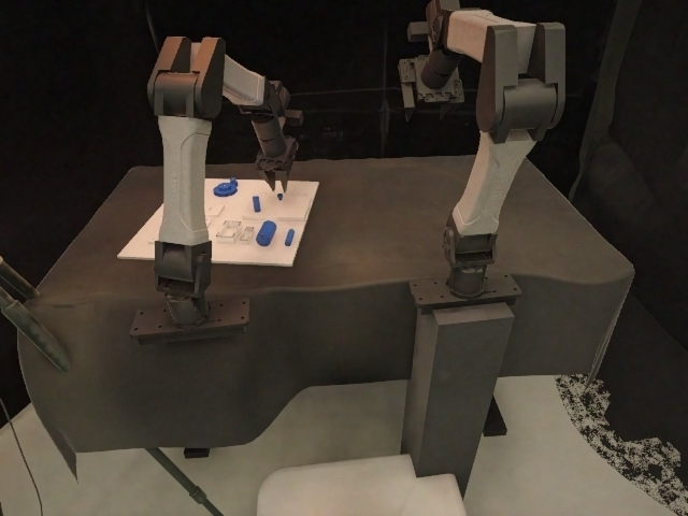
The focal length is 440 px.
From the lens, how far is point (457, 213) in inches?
29.39

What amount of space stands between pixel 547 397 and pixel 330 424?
0.75 metres

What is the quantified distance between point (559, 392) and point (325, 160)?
112.9 centimetres

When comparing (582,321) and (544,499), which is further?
(544,499)

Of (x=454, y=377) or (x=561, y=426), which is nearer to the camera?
(x=454, y=377)

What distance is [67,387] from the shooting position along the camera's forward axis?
819 millimetres

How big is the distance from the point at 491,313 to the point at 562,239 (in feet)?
1.05

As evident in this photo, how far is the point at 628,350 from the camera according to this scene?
1.64 metres

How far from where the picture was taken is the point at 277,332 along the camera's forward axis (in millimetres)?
899

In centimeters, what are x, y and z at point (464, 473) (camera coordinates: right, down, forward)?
(30.0, 53.5, 110.2)

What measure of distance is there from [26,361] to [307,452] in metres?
0.85

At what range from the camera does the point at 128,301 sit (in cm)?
85.7

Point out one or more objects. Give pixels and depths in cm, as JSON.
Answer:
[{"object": "large blue cylinder", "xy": [267, 237], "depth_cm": 95.9}]

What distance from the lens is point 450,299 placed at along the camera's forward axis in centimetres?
80.6

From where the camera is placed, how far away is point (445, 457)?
1.04 metres

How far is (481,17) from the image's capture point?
638mm

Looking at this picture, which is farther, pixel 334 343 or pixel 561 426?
pixel 561 426

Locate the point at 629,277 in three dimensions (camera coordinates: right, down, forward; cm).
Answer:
(57.3, 4.0, 89.1)
